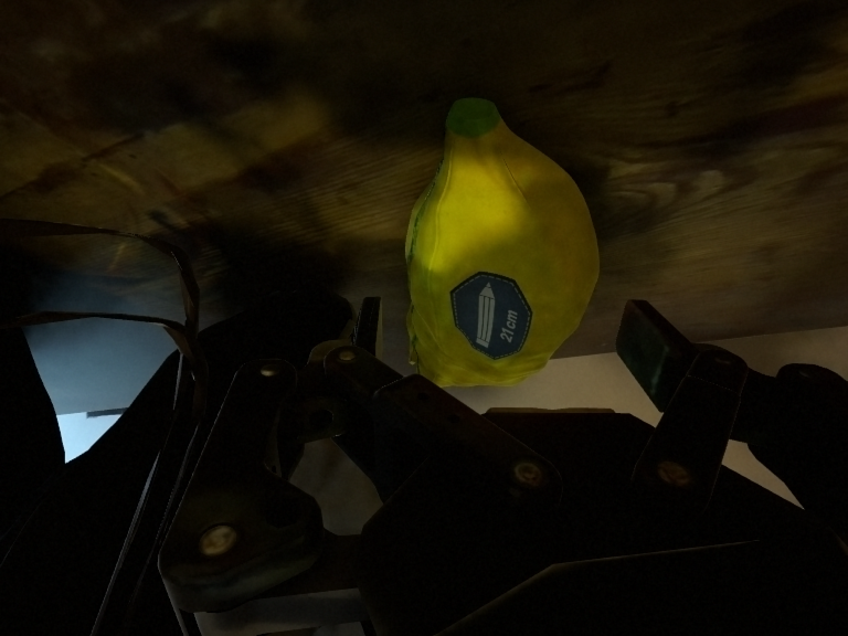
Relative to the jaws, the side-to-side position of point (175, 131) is 11.2 cm to the left.
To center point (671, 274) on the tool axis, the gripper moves 10.2 cm to the right and 1.2 cm down.
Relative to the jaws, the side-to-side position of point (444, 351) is 1.8 cm to the left.
